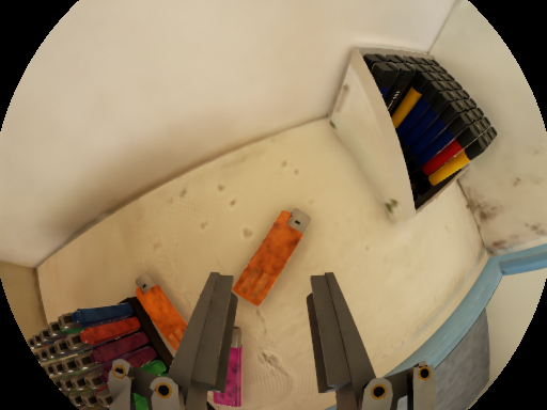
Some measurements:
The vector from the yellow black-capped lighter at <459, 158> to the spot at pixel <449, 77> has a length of 97 millimeters.
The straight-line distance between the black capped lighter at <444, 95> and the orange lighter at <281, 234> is 176 millimeters.
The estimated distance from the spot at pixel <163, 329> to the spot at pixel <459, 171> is 337 millimeters.
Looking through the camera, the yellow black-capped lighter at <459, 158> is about 104 millimeters away.
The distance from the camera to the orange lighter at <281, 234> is 139 millimeters.
